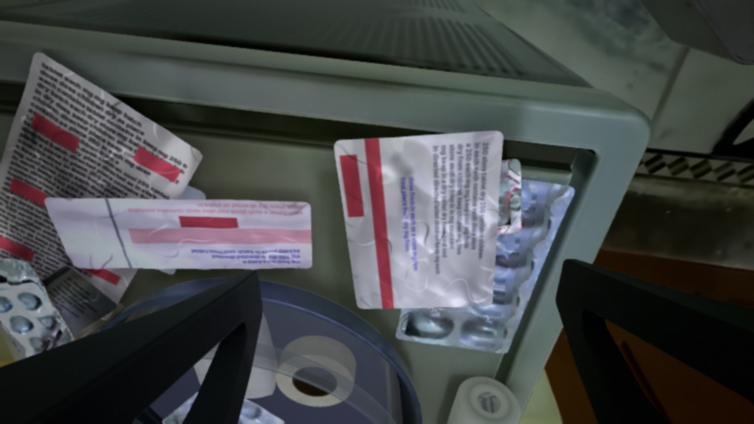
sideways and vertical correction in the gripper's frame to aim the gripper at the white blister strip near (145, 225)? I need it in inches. 4.6 inches to the left; 0.9 inches down
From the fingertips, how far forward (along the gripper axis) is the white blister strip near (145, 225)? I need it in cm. ~8.0 centimeters
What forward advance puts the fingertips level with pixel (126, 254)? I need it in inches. ~3.2 inches
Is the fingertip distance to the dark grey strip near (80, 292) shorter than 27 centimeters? Yes
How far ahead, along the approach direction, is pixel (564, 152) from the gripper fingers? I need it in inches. ~3.8 inches
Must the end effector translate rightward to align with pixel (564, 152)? Yes
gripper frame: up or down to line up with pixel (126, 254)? Down
